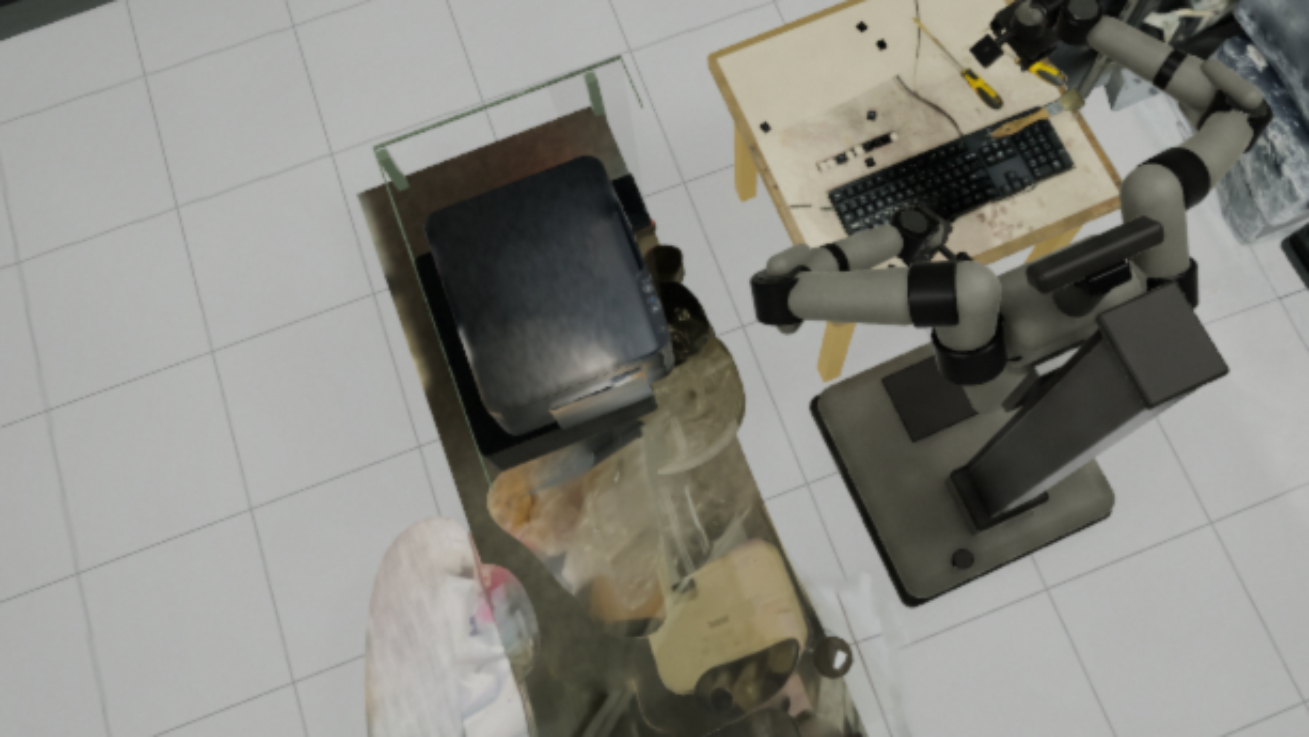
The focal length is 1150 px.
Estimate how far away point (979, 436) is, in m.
2.375
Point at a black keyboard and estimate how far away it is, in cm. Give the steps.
Position in the image: (1011, 171)
Endpoints: (841, 225), (1058, 137)
Apparent size = sqrt((1058 - 841)**2 + (225 - 137)**2) = 234 px
Physical size ~ 43.7 cm
Depth = focal length * physical size / apparent size = 1150 * 43.7 / 234 = 214.8 cm
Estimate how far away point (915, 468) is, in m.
2.358
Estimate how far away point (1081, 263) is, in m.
1.420
